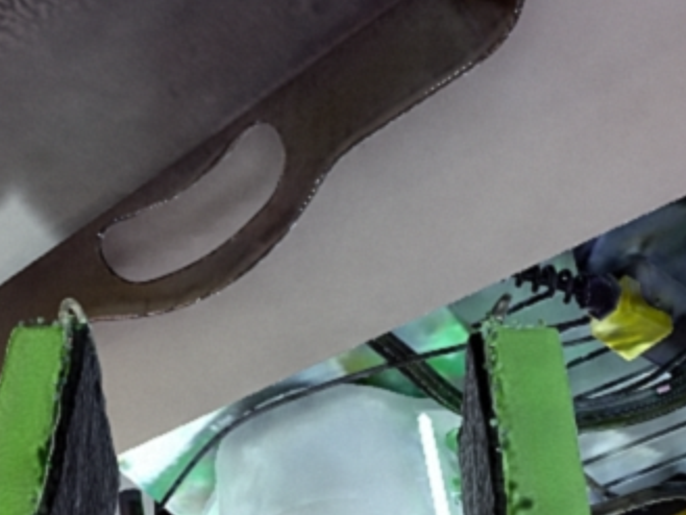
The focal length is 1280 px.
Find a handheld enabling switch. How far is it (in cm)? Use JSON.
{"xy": [620, 315], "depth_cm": 64.0}
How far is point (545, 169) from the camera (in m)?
0.46
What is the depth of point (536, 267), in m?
0.63
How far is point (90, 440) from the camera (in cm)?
12.5
